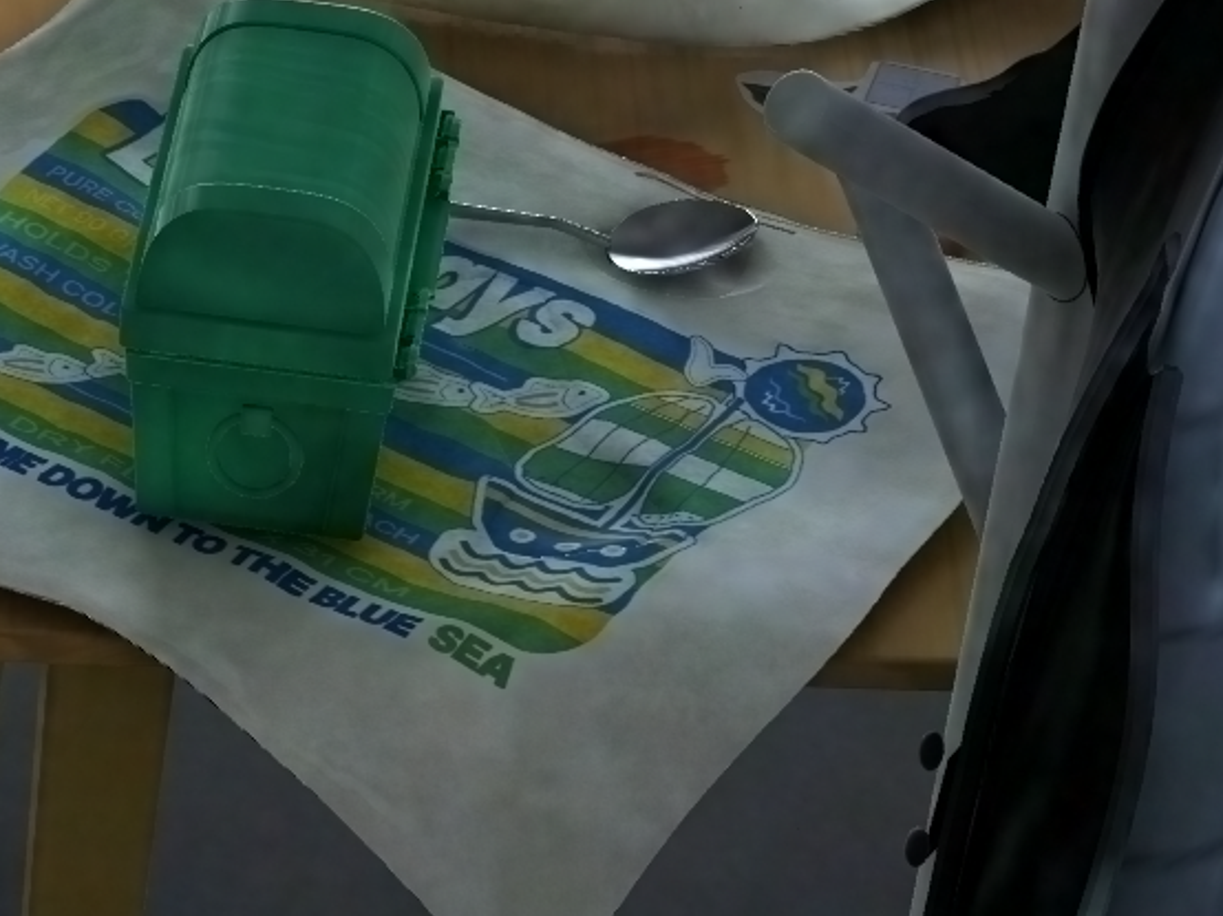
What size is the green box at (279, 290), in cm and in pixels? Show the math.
Real span ≈ 15.6 cm
Edges: (225, 525), (346, 4)
Apparent span = √((346 - 225)² + (525 - 4)²) = 535 px
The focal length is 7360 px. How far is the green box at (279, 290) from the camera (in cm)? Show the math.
Depth = focal length × real span / apparent span = 7360 × 15.6 / 535 = 214.6 cm
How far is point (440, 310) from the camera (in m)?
2.171
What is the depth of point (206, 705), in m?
2.871
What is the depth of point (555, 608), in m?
2.050
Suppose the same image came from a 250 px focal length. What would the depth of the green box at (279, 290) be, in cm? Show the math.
Depth = focal length × real span / apparent span = 250 × 15.6 / 535 = 7.3 cm
